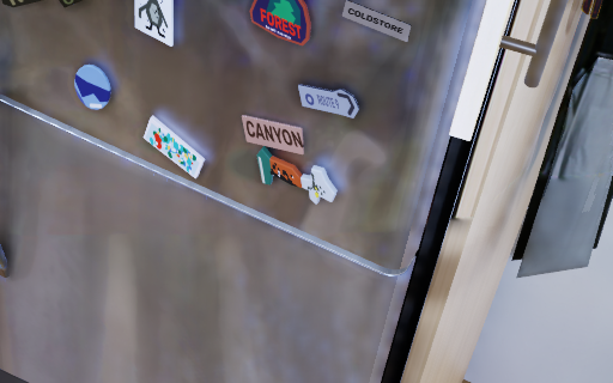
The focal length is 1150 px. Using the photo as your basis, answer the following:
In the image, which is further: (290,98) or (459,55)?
(290,98)

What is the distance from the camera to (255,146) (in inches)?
58.65

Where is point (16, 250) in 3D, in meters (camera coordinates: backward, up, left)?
(-1.921, -0.099, 0.485)

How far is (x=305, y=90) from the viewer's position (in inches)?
54.34

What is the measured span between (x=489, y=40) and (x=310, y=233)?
0.731 meters

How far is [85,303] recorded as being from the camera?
1922 millimetres

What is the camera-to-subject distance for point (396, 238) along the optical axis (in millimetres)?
1481

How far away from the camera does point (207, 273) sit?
1.711 metres

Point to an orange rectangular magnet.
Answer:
(283,140)

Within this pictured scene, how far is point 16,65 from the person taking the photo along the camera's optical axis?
1.612m

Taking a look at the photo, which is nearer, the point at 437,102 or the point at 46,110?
the point at 437,102

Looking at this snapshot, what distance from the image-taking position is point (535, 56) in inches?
34.42

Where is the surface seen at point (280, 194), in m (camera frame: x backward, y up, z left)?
(-1.526, -0.004, 0.034)

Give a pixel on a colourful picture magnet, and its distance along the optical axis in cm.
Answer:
(161, 132), 154.6 cm

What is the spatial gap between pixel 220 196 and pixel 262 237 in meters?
0.081

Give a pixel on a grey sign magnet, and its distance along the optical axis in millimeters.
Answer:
[341,96], 1360 millimeters

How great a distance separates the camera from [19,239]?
189.5 centimetres

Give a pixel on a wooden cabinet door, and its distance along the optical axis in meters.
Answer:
(477, 78), 0.876 meters

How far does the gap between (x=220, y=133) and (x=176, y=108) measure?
0.068 m

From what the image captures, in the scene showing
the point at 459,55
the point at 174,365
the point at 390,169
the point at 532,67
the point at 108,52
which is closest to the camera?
the point at 532,67

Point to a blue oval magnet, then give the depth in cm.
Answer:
[97, 81], 154.3 cm

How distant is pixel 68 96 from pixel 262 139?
12.28 inches
